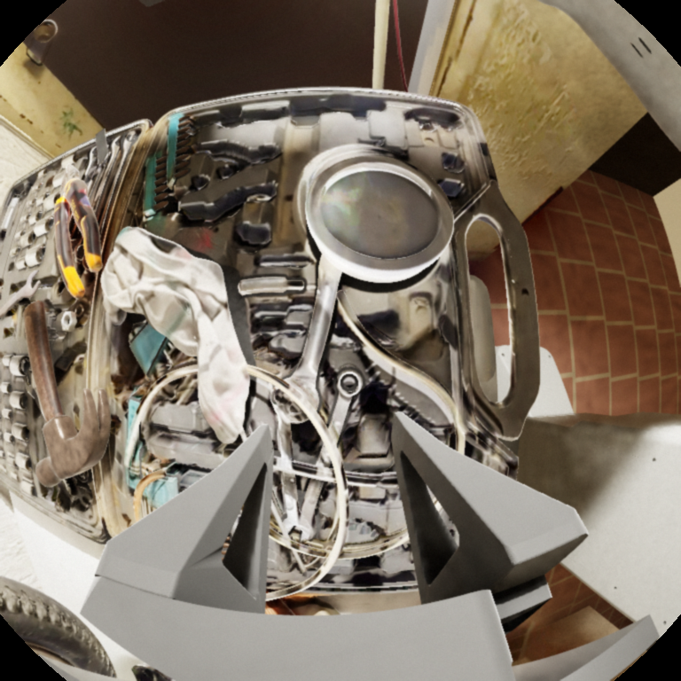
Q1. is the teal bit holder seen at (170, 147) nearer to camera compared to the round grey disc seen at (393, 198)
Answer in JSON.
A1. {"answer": false}

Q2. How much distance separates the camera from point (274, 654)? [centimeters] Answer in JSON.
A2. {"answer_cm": 2.5}

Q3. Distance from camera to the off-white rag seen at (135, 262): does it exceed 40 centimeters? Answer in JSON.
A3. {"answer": false}

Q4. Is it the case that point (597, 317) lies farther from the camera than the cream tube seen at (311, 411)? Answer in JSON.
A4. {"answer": true}

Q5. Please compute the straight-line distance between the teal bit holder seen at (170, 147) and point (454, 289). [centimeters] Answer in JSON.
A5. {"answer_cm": 30.2}

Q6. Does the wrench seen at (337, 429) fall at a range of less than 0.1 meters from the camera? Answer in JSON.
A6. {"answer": false}

